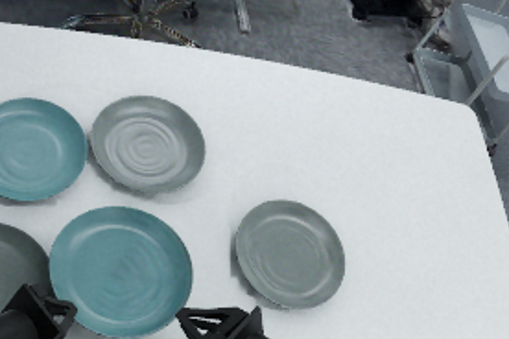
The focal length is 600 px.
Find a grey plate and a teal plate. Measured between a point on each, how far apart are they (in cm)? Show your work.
Grey plate: at (172, 140), depth ≈ 96.1 cm
Teal plate: at (133, 295), depth ≈ 75.8 cm
Difference across the image ≈ 22.9 cm
Depth difference = 96.1 - 75.8 = 20.3 cm
Straight-line distance = √(difference across the image² + depth difference²) = √(22.9² + 20.3²) = 30.6 cm
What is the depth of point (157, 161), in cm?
93.7
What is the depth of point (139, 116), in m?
0.965
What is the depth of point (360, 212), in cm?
100.5
